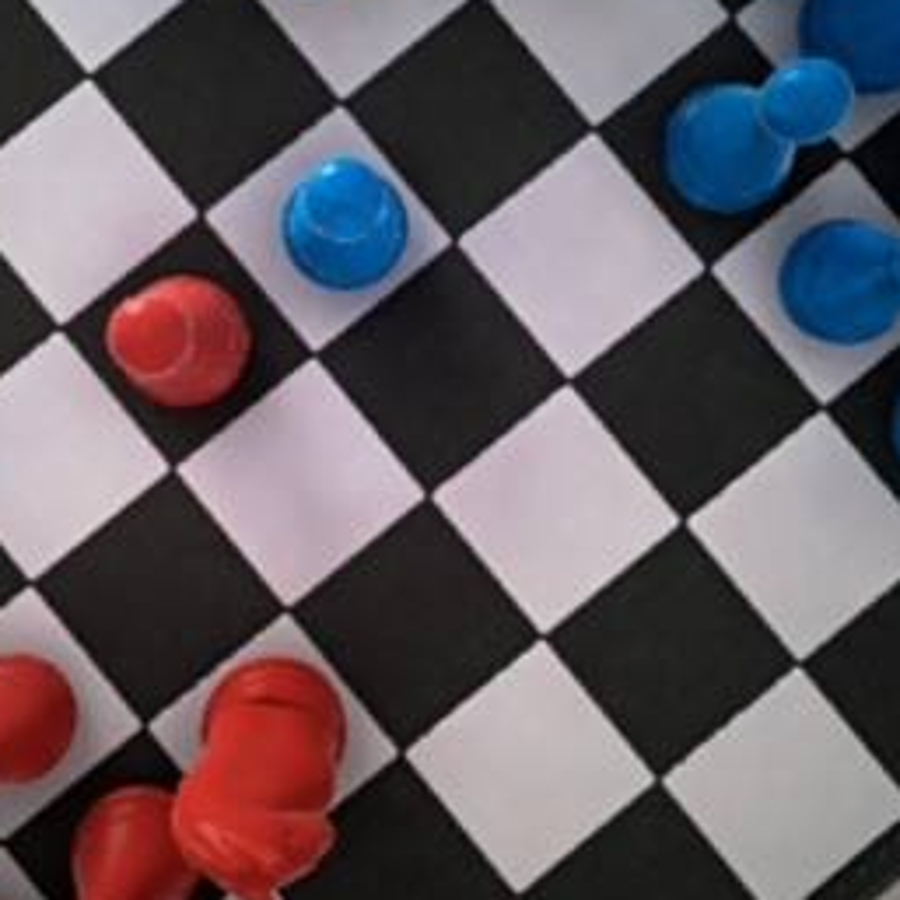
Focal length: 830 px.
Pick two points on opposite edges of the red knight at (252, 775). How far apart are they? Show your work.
True span ~ 1.4 cm
Endpoints: (200, 758), (332, 802)
Span in the image = sqrt((332 - 200)**2 + (802 - 758)**2) = 139 px
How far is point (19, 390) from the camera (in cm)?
10.0
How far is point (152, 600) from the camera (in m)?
0.100
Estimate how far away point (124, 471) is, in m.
0.100
